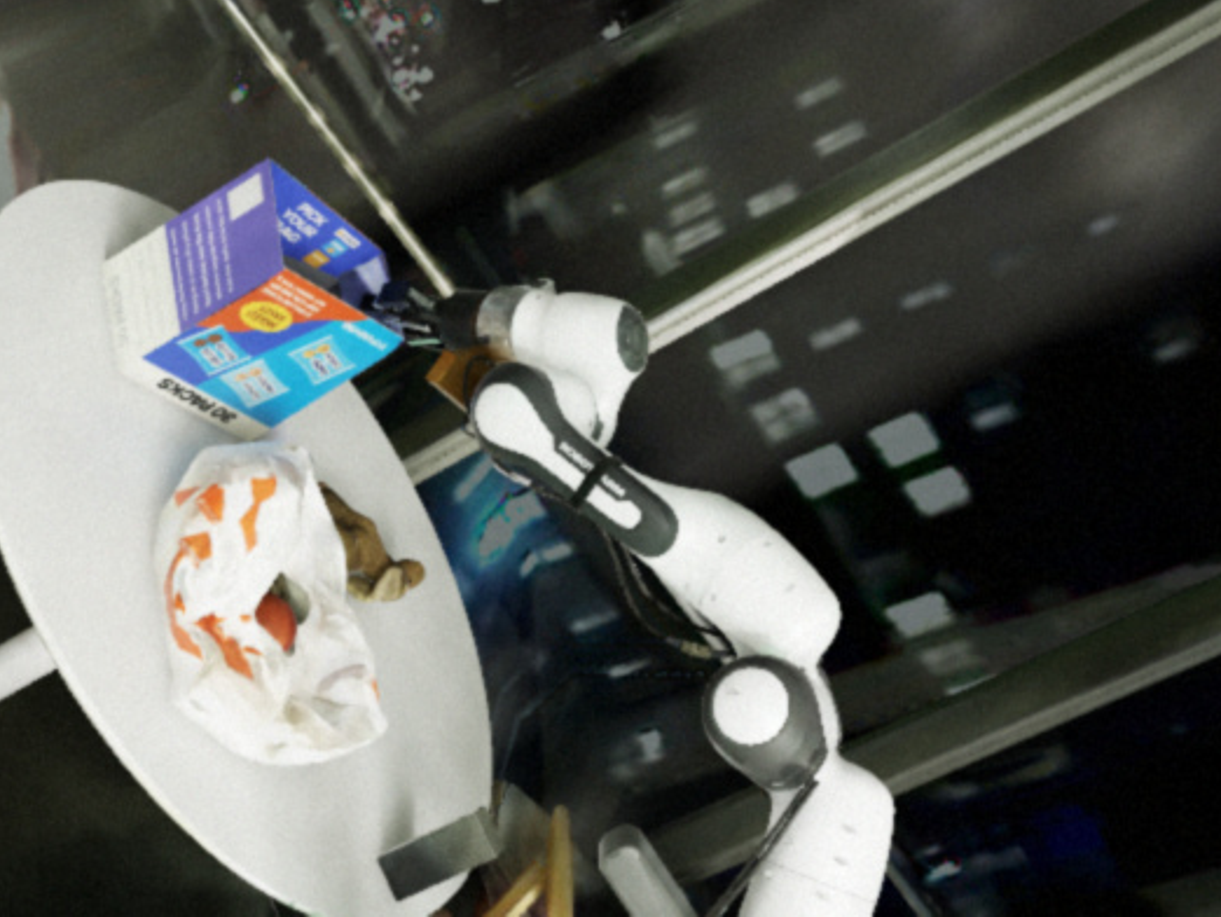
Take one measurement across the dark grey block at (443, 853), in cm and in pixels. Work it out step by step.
True size: about 13.0 cm
Endpoints: (386, 880), (495, 829)
Size in the image = sqrt((495 - 386)^2 + (880 - 829)^2) = 120 px
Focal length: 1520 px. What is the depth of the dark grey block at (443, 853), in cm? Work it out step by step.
Depth = focal length * true size / size in the image = 1520 * 13.0 / 120 = 164.7 cm
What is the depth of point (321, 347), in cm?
168.6
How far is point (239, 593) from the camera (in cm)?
145.3
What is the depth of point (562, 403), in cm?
153.5
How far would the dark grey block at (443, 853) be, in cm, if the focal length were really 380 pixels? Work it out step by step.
Depth = focal length * true size / size in the image = 380 * 13.0 / 120 = 41.2 cm
